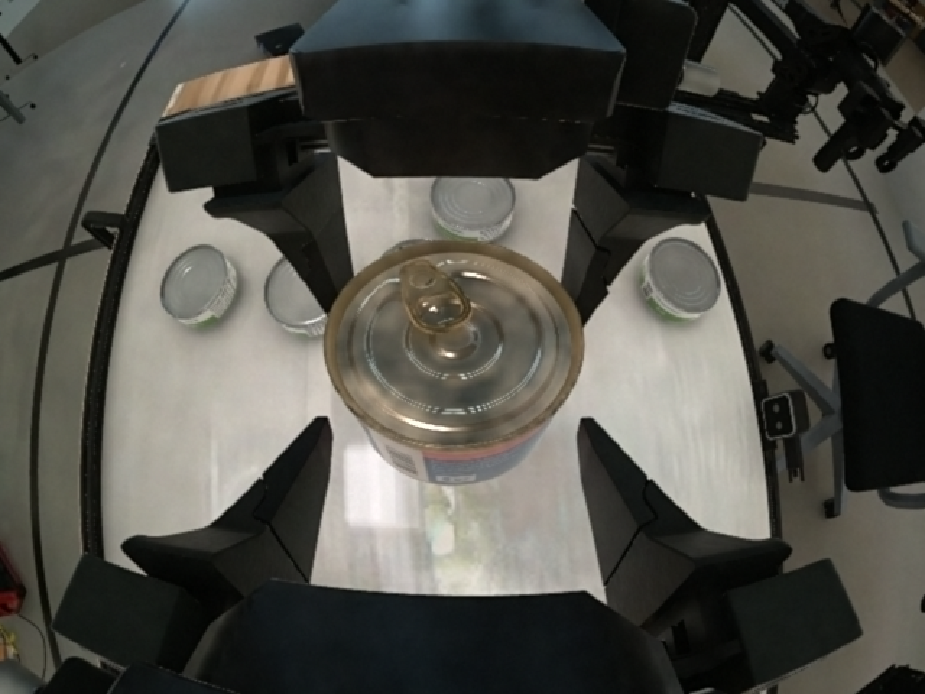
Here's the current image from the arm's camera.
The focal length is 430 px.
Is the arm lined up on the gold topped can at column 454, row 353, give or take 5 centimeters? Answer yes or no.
yes
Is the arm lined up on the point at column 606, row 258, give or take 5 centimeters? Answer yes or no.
no
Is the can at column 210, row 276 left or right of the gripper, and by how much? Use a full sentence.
The horizontal offset in the image from the tool tip to the can at column 210, row 276 is 25.6 centimeters left.
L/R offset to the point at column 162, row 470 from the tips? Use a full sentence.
The lateral offset of the point at column 162, row 470 from the gripper fingertips is 30.5 centimeters left.
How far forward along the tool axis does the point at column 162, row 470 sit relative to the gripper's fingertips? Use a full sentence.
The gripper's remaining advance to be level with the point at column 162, row 470 is 11.7 centimeters.
